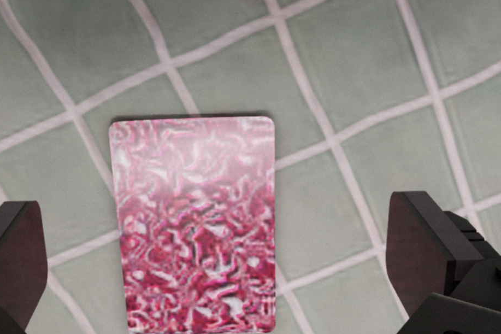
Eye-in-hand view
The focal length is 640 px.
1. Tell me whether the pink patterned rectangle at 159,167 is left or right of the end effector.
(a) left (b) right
a
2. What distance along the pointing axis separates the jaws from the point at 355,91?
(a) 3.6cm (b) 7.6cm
b
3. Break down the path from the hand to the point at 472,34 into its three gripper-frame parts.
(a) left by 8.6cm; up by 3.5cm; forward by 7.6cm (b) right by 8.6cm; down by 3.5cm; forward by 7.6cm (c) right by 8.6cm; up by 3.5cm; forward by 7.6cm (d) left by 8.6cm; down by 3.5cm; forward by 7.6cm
c
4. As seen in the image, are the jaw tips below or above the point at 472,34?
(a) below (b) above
a
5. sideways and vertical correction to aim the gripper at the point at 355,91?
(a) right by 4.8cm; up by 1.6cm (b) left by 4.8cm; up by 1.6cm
a
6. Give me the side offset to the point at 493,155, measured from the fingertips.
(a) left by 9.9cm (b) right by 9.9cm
b
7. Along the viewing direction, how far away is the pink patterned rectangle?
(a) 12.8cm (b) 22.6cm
b
